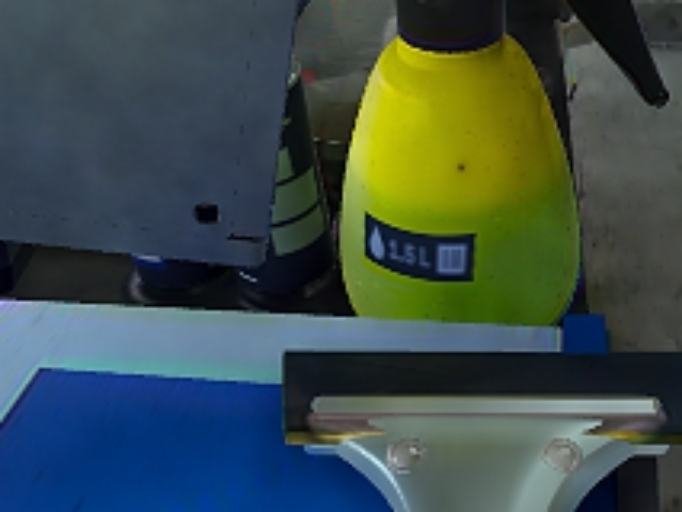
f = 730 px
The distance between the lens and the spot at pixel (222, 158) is 12.5 cm.
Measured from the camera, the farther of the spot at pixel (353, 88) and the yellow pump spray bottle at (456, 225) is the spot at pixel (353, 88).
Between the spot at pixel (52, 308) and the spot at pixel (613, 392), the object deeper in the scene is the spot at pixel (52, 308).
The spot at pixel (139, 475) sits 21.0 cm from the camera.
